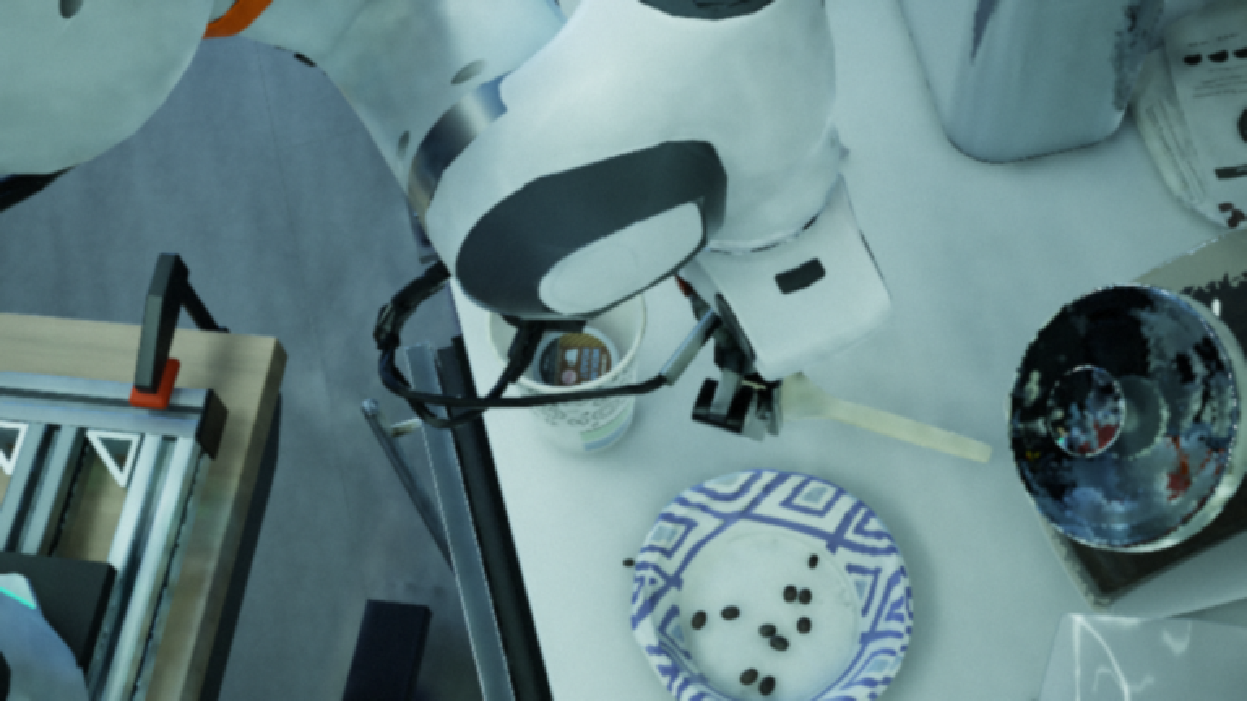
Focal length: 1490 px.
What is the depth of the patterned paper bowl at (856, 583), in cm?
80.7
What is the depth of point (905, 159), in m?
0.97
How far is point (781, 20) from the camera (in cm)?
53.1
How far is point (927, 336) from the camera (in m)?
0.91
